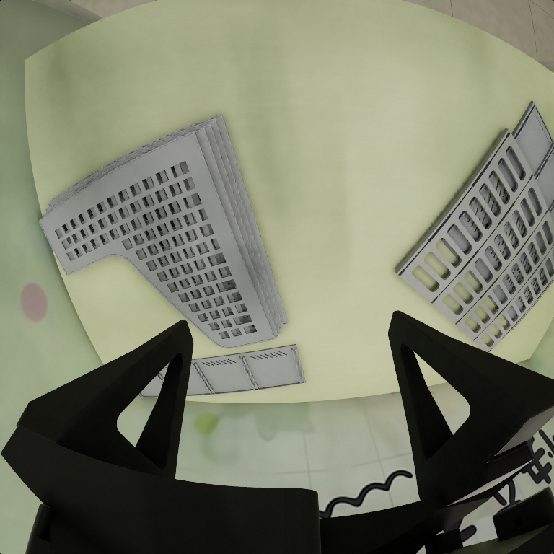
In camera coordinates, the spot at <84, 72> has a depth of 18 cm.
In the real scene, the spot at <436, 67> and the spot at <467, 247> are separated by 23 cm, point to point.
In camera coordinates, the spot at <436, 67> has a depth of 19 cm.
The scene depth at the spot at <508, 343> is 41 cm.
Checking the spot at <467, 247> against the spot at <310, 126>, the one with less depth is the spot at <310, 126>.
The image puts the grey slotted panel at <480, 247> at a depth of 29 cm.
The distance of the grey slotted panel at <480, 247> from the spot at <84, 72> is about 54 cm.
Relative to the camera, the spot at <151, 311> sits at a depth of 34 cm.
